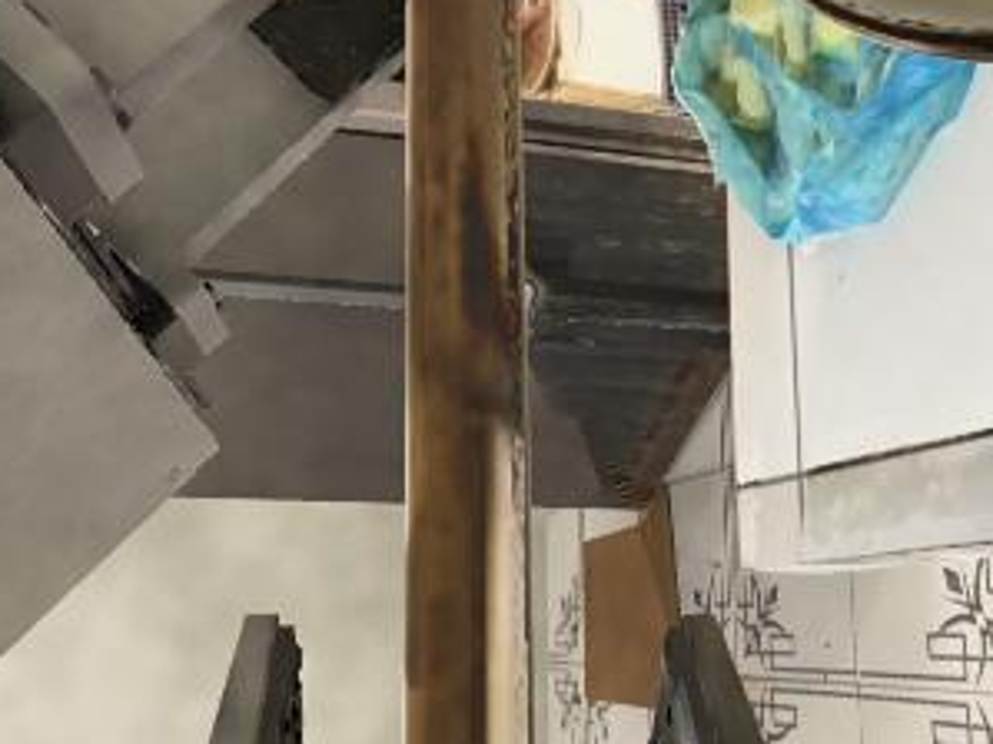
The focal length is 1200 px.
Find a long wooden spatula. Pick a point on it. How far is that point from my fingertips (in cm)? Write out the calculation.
Where the fingertips would meet: at (479, 690), depth ≈ 15.2 cm
Long wooden spatula: at (479, 293), depth ≈ 16.0 cm
Forward = object depth − fingertip depth = 16.0 − 15.2 = 0.8 cm
Right of the fingertips ≈ 0.0 cm
Down from the fingertips ≈ -5.1 cm
Total distance = √(forward² + right² + down²) = √(0.8² + 0.0² + (-5.1)²) = 5.2 cm
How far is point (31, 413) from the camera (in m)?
0.17
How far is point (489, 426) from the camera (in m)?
0.16
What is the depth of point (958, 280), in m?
0.61
